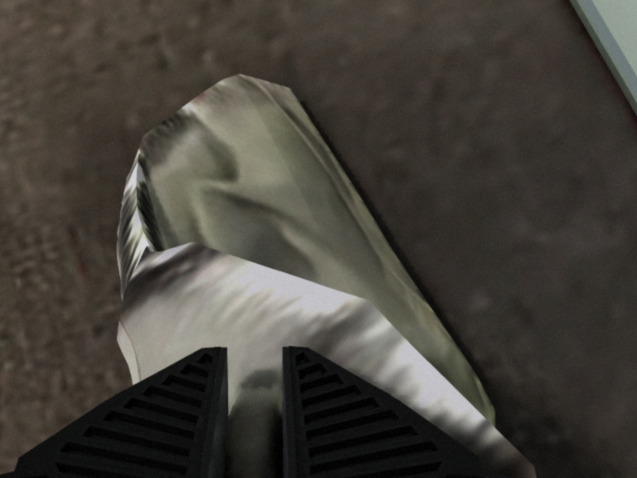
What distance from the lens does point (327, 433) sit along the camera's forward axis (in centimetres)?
14.3

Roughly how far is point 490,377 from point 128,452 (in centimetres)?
22.1

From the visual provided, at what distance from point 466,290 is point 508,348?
2.4 centimetres

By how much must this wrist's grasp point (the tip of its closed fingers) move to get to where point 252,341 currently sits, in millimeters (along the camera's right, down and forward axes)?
(-2, -12, 19)

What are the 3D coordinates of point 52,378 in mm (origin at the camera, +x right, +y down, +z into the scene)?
(-95, 50, 355)

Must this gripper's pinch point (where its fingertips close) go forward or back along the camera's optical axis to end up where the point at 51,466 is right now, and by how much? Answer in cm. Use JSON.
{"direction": "back", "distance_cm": 4.0}

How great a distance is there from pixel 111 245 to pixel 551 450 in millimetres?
171

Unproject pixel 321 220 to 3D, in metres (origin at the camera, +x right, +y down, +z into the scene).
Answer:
(0.001, -0.006, 0.317)

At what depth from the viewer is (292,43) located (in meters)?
0.386

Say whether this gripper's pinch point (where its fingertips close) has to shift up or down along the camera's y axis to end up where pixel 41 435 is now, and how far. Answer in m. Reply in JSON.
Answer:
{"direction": "down", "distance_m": 0.038}

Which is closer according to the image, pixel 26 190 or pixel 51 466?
pixel 51 466

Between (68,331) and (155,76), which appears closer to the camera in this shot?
(68,331)

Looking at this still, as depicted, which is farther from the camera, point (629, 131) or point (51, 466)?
point (629, 131)

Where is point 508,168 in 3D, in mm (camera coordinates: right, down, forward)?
(67, -25, 360)

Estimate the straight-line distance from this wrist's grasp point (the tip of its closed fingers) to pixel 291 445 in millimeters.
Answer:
35

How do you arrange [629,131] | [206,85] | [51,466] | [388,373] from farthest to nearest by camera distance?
[206,85] → [629,131] → [388,373] → [51,466]

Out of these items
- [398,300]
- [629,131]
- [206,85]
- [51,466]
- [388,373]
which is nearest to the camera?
[51,466]

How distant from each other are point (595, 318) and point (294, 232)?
0.358ft

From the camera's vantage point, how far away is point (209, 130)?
0.316m

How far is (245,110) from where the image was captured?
0.331 metres

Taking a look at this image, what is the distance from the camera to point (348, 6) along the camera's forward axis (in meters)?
0.388

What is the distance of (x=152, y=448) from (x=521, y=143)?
0.253m

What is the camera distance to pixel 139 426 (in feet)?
0.470

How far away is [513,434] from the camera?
13.06 inches

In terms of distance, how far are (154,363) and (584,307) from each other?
0.608 feet

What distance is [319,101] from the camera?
0.377 meters

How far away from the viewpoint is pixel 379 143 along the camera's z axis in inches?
14.52
